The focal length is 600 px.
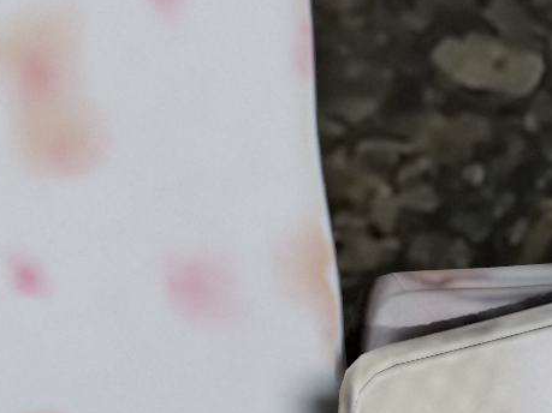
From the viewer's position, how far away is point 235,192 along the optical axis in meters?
0.134

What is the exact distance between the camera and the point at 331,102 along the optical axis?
0.134 m

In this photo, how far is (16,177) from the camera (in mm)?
129

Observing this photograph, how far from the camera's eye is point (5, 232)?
132mm

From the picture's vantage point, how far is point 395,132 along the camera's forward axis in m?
0.137

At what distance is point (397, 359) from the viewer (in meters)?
0.103

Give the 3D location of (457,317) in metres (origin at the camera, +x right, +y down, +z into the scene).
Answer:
(0.039, 0.024, 0.124)

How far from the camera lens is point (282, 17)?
126 mm

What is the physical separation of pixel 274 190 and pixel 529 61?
70 mm

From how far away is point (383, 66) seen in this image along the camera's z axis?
5.23 inches

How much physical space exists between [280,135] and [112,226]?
4.4cm

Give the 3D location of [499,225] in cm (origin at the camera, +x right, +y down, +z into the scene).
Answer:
(5.7, 0.4, 14.4)

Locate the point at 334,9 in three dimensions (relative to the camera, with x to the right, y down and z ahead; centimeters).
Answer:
(1.2, -4.5, 12.9)

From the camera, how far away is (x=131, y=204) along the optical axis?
13.3cm
